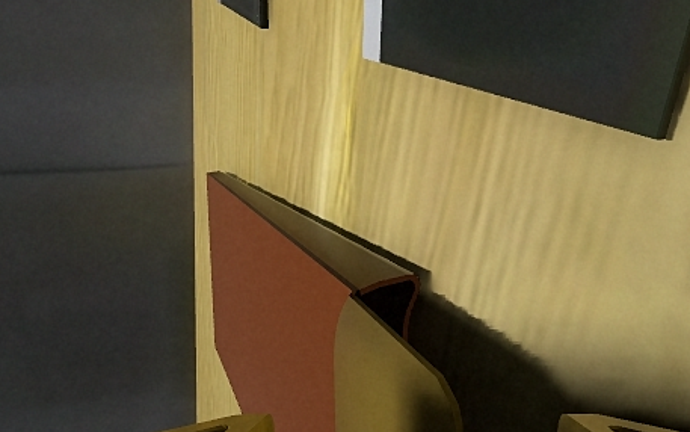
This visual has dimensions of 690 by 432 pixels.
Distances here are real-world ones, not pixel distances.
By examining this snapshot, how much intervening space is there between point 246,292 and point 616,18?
18.9cm

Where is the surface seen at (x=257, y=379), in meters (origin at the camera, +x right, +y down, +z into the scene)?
(-0.038, 0.073, 0.219)

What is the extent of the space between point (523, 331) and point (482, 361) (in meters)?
0.02

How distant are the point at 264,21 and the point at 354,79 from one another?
83 mm

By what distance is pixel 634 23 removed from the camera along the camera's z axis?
67mm

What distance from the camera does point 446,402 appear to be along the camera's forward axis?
82 millimetres

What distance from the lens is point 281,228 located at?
0.565ft

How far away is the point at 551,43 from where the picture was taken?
0.264ft

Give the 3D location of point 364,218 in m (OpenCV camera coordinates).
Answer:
(0.007, 0.001, 0.155)

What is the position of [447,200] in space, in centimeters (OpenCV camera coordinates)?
(2.5, -0.4, 11.6)

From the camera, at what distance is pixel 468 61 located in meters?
0.10

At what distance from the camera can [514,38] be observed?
0.289ft

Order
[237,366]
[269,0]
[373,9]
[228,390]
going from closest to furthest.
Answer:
[373,9], [269,0], [237,366], [228,390]

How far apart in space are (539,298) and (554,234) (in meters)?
0.01

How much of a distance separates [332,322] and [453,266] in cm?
3.6

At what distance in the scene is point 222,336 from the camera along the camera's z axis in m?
0.30

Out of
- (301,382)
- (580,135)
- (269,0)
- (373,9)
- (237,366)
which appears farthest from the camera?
(237,366)

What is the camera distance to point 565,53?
0.08 m

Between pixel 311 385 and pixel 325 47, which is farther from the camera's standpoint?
pixel 325 47

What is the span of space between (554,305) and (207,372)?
1.278ft

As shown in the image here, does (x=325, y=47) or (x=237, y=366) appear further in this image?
(x=237, y=366)

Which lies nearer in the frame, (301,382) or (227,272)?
(301,382)

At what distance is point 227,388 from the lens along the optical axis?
362 mm
